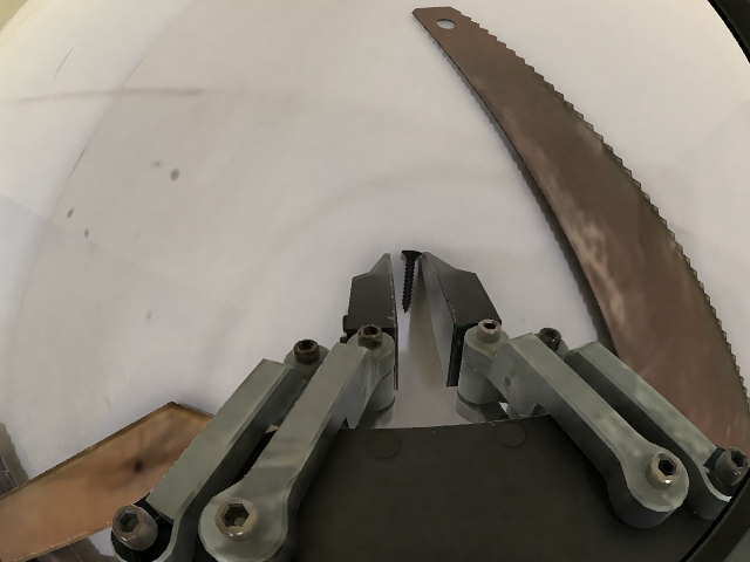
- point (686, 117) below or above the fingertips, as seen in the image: above
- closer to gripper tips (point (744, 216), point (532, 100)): point (532, 100)
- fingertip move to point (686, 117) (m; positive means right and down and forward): [0.211, -0.086, 0.069]
